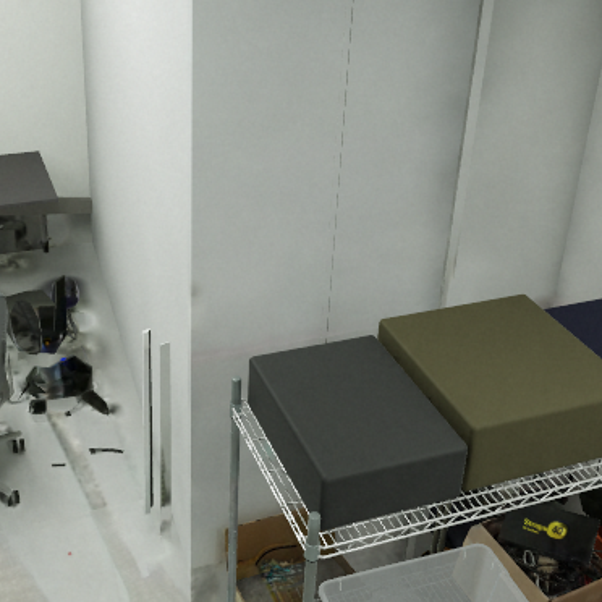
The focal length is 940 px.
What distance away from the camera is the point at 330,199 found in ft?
9.857

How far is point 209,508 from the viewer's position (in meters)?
3.521

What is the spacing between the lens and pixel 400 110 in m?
2.920

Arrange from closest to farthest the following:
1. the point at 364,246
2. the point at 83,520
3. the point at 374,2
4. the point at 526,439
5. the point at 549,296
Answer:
the point at 526,439
the point at 374,2
the point at 364,246
the point at 549,296
the point at 83,520

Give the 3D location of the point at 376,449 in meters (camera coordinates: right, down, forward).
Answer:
(0.161, 0.317, 2.089)

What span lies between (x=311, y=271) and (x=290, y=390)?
0.932 metres

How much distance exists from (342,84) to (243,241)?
0.584 metres

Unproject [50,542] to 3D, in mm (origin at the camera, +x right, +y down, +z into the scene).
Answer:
(-1065, 1021, 4039)

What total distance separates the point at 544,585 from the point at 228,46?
5.966 feet

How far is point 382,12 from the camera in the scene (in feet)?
8.947

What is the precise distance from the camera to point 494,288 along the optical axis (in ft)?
11.198

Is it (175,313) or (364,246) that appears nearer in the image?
(364,246)

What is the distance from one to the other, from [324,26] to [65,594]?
2.484 metres

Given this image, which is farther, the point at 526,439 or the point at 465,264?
the point at 465,264

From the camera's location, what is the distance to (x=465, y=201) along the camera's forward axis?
3.172 m

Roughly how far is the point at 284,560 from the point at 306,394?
160.0 centimetres

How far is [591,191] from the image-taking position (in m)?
3.231

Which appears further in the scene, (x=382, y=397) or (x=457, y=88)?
(x=457, y=88)

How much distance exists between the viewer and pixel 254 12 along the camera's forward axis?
259.8cm

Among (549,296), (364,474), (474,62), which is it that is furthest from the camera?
(549,296)

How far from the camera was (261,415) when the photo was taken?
2331 millimetres

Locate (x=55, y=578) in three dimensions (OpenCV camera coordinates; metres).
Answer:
(-1.001, 1.122, 3.882)

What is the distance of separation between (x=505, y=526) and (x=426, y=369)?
0.895 meters
